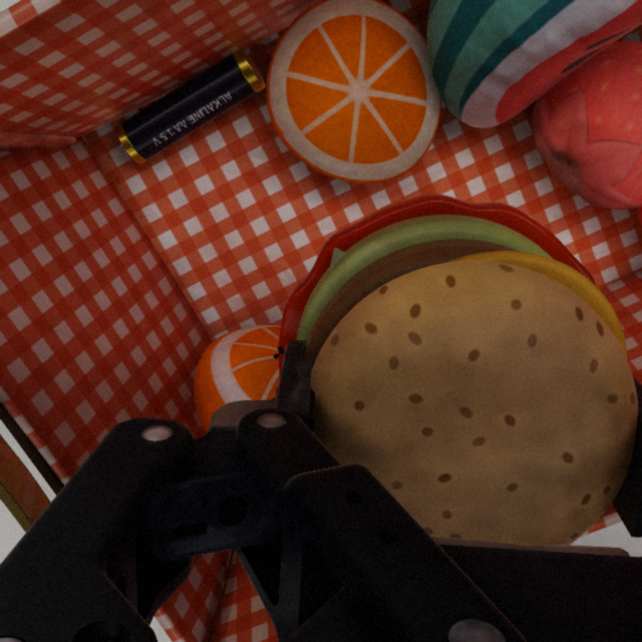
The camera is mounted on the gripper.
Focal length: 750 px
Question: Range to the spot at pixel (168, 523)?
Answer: About 120 millimetres

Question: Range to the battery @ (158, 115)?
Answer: About 239 millimetres

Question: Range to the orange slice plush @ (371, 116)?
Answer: About 213 millimetres

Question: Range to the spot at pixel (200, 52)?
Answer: About 218 millimetres

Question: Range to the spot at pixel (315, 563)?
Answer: About 105 millimetres

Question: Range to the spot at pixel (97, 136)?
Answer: About 254 millimetres

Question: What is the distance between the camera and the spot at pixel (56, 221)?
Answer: About 227 millimetres

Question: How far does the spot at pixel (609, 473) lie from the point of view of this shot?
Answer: About 141 millimetres

